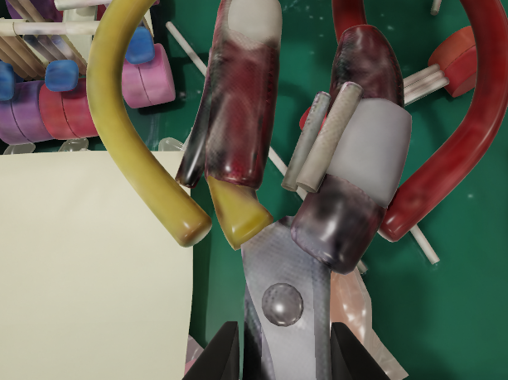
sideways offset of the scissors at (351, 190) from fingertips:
16 mm to the right.
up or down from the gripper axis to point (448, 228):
Down.
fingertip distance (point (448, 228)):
154 mm.
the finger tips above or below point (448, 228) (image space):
Below.
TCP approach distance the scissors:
15 mm.
